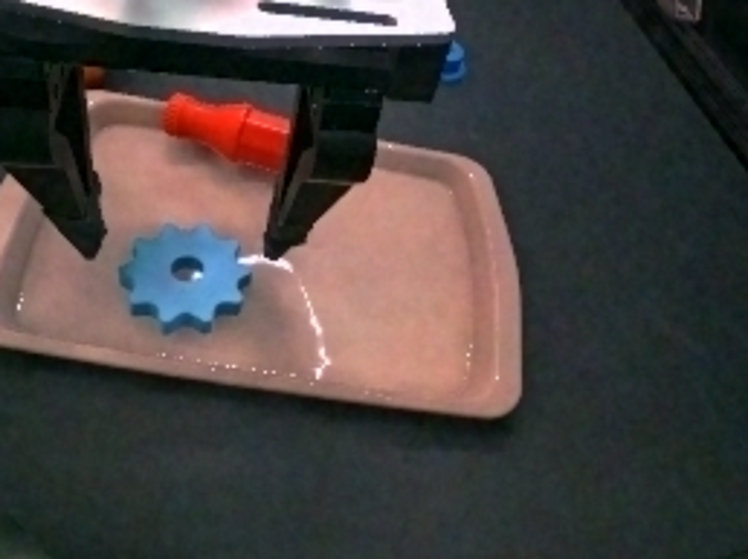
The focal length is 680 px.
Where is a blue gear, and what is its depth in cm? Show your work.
Position in the image: (218, 267)
Edges: (118, 279), (251, 279)
Size in the image = 251 - 118 = 133 px
Actual size ≈ 5.3 cm
Depth = focal length · actual size / size in the image = 680 · 5.3 / 133 = 27.1 cm
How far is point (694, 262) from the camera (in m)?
0.349
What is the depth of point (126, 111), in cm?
33.9
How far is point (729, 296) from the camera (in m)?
0.336
